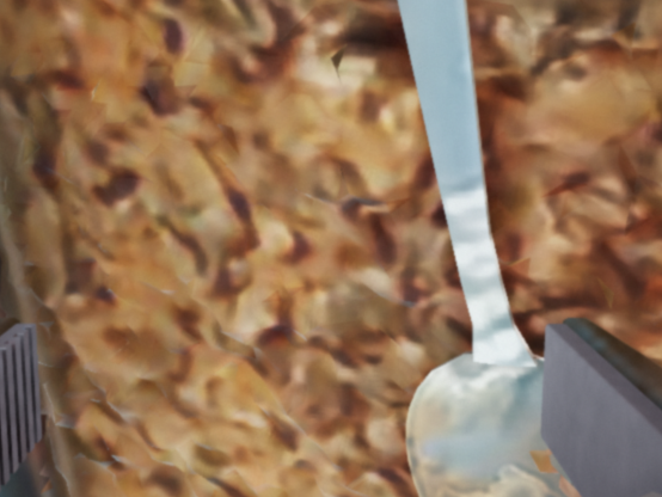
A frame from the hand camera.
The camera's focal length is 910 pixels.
<question>Under 0.38 m from the camera, the surface at 648,306? Return JSON.</question>
<answer>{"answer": true}</answer>
<question>Estimate the camera's range to the surface at 567,253. Answer in meters. Return JSON.</question>
<answer>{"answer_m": 0.243}</answer>
<question>Estimate how far from the lens the surface at 368,417 is. Answer in meters. Return JSON.</question>
<answer>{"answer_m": 0.297}</answer>
<question>In this picture, how far from the camera is the surface at 655,42 in meters? Return JSON.</question>
<answer>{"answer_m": 0.201}</answer>
